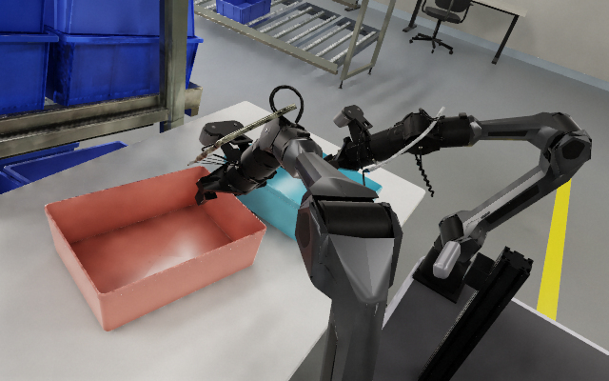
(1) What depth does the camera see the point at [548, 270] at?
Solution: The point at [548, 270] sits about 2.336 meters away.
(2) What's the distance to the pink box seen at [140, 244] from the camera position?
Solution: The pink box seen at [140, 244] sits about 0.853 meters away.
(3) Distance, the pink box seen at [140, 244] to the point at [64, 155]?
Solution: ~0.887 meters
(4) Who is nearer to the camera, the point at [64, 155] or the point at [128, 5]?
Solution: The point at [128, 5] is nearer.
